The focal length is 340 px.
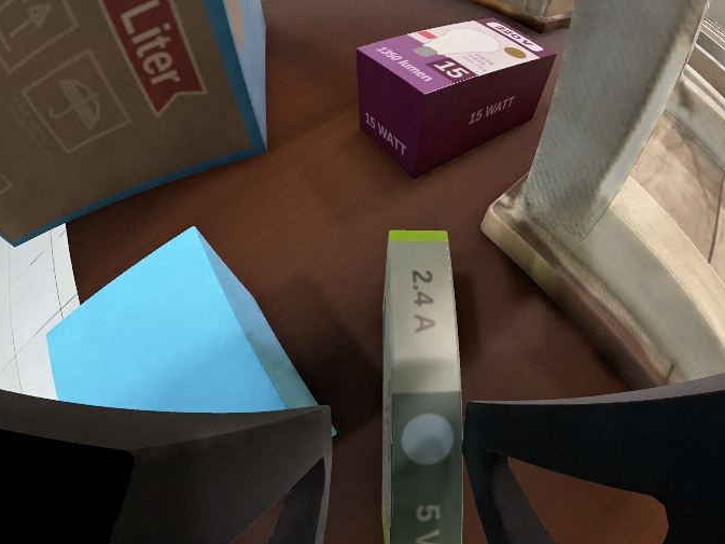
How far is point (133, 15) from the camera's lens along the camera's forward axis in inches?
4.23

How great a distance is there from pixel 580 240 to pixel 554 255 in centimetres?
1.7

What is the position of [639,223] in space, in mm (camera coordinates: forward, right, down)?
(119, 130, -21)

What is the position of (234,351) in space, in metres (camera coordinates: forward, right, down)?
(0.093, -0.038, 0.024)

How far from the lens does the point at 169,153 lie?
19.8cm

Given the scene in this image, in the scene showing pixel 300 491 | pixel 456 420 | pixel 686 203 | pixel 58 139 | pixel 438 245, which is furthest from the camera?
pixel 686 203

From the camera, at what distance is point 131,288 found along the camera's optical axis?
0.337 ft

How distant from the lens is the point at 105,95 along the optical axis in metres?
0.14

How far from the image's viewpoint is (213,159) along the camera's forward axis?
218 mm

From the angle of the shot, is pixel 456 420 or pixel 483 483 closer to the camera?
pixel 483 483

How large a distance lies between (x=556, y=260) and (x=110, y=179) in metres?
0.30

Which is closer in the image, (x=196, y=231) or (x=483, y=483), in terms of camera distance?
(x=483, y=483)

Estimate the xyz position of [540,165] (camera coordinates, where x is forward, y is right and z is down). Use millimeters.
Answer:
(143, 87, -52)

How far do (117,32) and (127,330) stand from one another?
0.508 ft

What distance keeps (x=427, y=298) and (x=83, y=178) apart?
25.6 cm

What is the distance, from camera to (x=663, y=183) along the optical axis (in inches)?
7.34

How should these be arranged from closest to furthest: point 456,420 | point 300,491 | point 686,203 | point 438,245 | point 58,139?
point 300,491 → point 456,420 → point 438,245 → point 58,139 → point 686,203

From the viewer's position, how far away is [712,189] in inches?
7.33

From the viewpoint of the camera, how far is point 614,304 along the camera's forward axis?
0.15 m

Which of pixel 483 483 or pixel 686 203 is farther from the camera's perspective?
pixel 686 203

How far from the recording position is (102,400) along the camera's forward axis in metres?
0.09

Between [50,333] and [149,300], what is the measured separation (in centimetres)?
5.7

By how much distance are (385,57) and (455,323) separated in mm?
158
